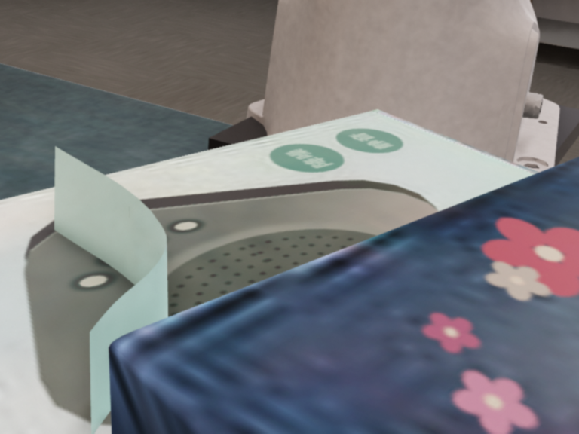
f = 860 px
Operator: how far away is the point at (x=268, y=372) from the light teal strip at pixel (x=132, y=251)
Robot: 84 millimeters.
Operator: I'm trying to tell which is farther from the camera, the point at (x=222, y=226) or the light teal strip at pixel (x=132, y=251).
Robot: The point at (x=222, y=226).
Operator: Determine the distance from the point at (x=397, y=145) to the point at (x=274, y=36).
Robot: 274 millimeters.
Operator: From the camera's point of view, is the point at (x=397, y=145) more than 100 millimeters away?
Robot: Yes.
